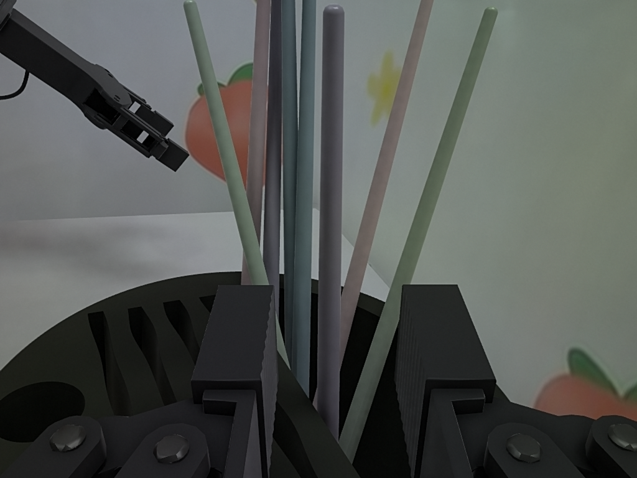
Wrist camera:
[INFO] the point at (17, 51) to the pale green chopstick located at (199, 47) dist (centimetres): 29.1
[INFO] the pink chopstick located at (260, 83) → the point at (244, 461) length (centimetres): 12.6
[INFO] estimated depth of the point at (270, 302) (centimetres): 7.4
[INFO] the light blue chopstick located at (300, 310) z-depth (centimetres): 18.6
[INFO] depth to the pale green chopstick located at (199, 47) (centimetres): 14.7
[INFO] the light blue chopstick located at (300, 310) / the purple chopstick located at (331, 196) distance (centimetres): 8.6
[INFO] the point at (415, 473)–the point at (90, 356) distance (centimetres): 11.0
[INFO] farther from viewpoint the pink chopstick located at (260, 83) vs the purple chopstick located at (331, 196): pink chopstick
